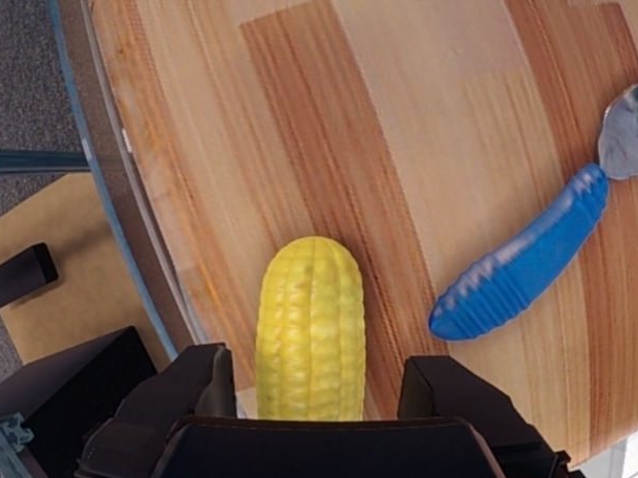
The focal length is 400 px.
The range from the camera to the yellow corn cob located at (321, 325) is 0.096m.
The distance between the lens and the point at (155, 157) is 0.117m.
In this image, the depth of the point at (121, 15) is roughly 0.109m.
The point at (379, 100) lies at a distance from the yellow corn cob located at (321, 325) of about 0.069m.
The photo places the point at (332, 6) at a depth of 0.110m.
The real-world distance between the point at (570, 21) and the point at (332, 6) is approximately 0.088m.
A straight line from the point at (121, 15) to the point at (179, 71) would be 0.034m long.
